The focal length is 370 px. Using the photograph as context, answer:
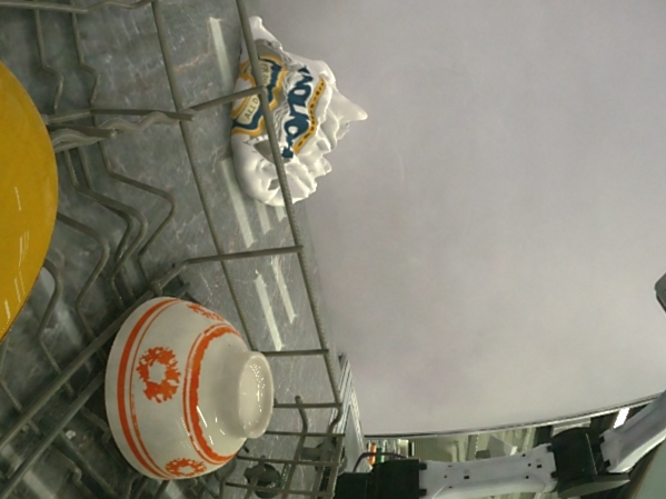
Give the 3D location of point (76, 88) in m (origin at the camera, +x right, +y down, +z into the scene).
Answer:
(-0.146, -0.095, 0.165)

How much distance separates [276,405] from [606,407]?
0.94 m

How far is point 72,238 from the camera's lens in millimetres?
162

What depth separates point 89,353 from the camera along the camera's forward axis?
0.15 metres

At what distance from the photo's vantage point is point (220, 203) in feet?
1.08

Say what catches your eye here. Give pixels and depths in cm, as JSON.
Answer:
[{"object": "metal wire dish rack", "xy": [329, 459], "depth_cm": 26.4}]

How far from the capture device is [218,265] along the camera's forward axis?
12.33 inches

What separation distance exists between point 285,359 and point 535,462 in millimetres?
373

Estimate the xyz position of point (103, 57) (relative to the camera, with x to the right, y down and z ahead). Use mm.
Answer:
(-145, -126, 186)

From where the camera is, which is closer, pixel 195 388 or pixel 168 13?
pixel 195 388

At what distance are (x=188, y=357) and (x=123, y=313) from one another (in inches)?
2.06

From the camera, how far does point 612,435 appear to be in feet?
1.23

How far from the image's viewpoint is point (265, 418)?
7.93 inches

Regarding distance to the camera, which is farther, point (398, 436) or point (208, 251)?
point (398, 436)

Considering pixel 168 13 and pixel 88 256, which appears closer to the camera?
pixel 88 256

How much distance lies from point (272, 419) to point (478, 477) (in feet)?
0.96

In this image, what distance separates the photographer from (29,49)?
0.421ft

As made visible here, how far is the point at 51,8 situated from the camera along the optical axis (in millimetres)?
130
